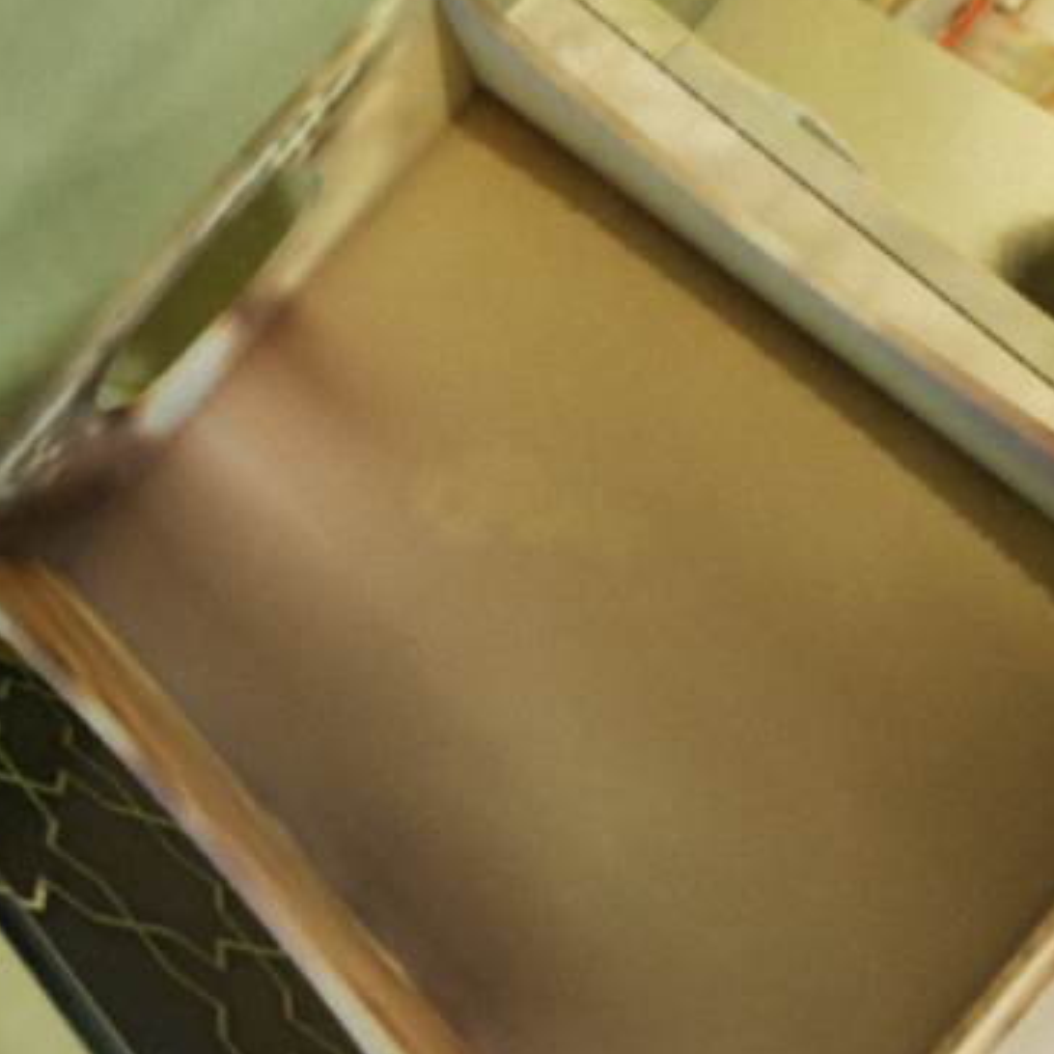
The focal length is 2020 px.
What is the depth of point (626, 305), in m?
0.893
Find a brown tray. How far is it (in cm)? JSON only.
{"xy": [499, 563], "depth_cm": 86.7}
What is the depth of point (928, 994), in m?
0.731
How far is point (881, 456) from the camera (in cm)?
81.9
